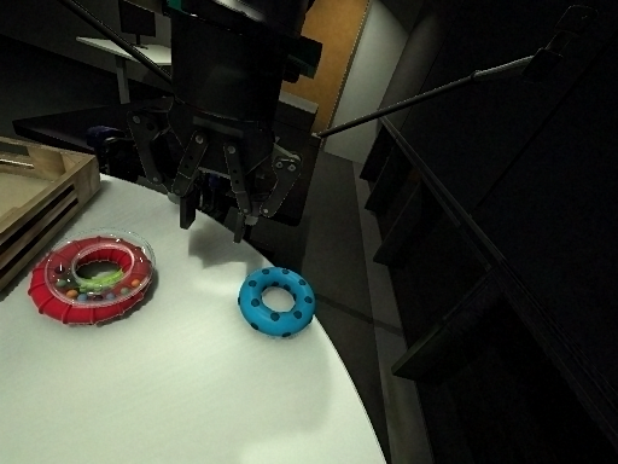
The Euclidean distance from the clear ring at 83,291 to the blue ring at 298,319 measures 0.201 meters.
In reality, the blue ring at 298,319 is 0.092 meters wide.
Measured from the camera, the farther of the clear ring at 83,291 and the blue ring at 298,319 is the blue ring.
